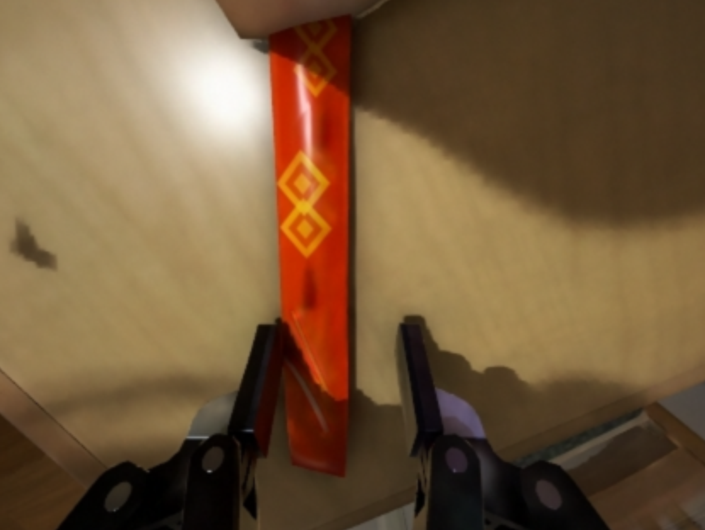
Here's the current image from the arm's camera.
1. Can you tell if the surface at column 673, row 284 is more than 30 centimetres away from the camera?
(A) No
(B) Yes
A
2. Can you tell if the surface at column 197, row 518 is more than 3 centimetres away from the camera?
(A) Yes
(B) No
A
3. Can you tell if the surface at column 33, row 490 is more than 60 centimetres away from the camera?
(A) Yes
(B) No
A
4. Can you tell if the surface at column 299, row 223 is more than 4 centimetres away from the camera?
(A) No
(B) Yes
B
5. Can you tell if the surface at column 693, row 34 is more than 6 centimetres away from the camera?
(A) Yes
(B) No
A
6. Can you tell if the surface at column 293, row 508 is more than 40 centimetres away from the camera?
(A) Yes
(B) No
B
